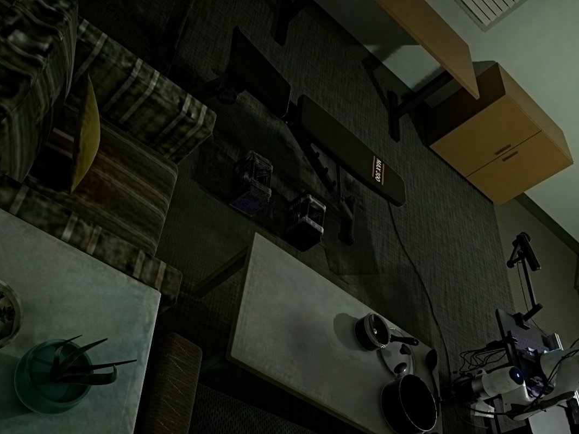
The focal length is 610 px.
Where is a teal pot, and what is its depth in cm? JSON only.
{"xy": [55, 387], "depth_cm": 121.3}
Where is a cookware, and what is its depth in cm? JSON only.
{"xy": [375, 333], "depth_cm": 251.3}
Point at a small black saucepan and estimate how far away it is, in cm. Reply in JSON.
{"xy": [367, 345], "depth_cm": 247.5}
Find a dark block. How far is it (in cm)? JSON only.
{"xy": [257, 170], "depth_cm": 314.7}
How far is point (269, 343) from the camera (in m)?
2.142
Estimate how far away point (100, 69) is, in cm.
202.6
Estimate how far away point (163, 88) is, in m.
2.133
